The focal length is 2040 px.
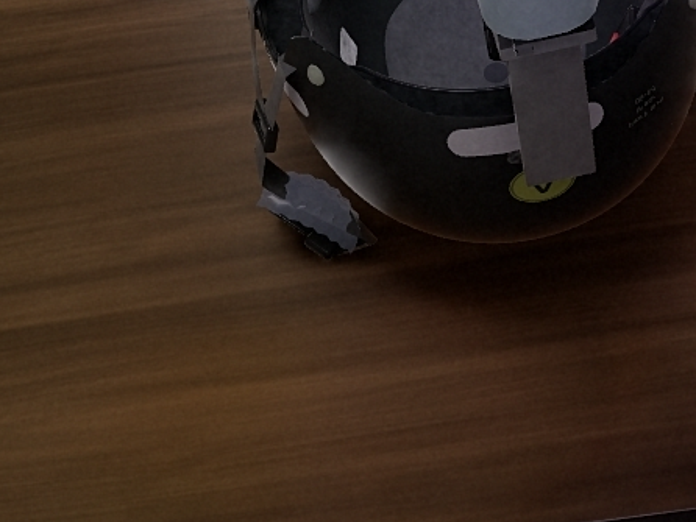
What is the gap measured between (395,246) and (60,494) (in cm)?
20.5

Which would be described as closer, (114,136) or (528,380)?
(528,380)

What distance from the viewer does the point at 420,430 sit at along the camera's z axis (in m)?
0.943

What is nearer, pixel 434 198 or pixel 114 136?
pixel 434 198

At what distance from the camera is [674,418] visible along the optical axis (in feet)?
3.038

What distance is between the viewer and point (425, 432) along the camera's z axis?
0.942 m

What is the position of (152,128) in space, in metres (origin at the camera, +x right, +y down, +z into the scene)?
(-0.105, -0.071, 1.096)

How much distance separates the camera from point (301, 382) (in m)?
0.971

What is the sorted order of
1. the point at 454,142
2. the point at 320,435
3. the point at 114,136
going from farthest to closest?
the point at 114,136 → the point at 320,435 → the point at 454,142

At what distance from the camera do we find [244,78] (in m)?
1.111

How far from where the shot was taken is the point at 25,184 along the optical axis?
3.553ft

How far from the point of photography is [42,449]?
3.177ft

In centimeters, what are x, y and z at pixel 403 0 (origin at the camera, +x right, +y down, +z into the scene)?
(2.9, -13.5, 105.5)

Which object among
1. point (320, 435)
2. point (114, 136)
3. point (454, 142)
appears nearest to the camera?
point (454, 142)

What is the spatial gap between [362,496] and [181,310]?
14.8 centimetres

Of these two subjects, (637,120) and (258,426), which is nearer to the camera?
(637,120)

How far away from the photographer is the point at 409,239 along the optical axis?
1019 mm

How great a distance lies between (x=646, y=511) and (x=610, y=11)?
27.0 centimetres

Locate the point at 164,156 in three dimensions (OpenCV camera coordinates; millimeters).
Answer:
(-97, -55, 1081)

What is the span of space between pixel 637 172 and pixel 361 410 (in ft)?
0.557

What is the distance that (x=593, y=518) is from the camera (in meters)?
0.898

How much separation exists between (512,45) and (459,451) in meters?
0.232

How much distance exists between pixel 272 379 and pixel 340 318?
47 millimetres
